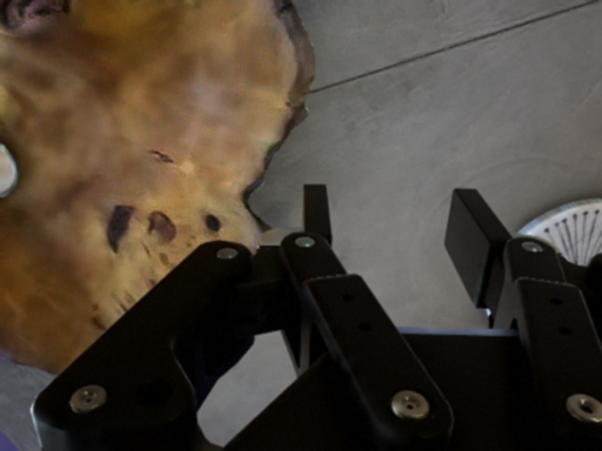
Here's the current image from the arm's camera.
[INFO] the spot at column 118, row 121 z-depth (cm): 21
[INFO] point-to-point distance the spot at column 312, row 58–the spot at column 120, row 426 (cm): 14
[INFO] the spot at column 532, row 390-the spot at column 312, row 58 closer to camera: spot at column 532, row 390
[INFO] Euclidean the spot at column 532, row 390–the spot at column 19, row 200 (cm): 23
